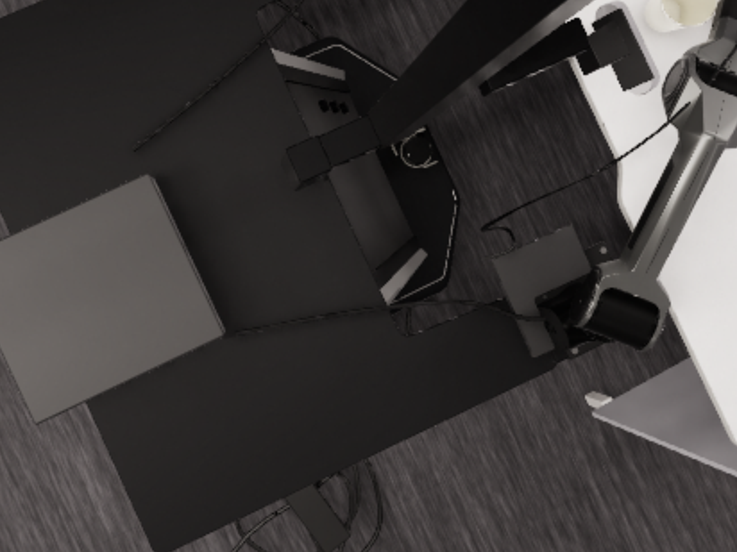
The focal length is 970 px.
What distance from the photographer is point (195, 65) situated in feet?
4.207

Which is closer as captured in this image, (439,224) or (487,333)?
(487,333)

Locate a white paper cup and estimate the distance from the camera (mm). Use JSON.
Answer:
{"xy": [682, 2], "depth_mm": 1336}

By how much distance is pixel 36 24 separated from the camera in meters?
1.252

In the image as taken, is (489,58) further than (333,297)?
No

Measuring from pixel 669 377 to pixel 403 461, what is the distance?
562mm

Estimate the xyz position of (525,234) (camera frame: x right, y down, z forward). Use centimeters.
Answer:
(33.2, -8.9, 209.1)

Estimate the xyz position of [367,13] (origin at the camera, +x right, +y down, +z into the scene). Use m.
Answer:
(-0.002, -0.560, 2.039)

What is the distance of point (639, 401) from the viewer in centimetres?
193.1

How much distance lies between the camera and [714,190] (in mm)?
1358

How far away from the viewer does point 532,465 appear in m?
2.098

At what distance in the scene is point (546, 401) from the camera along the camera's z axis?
210.1 centimetres

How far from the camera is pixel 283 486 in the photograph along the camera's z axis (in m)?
1.305

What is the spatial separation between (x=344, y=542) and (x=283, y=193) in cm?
97.8

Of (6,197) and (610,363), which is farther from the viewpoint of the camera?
(610,363)

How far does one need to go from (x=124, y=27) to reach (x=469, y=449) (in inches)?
47.09

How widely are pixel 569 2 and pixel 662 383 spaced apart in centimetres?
153.6

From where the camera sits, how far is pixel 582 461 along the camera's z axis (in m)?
2.113
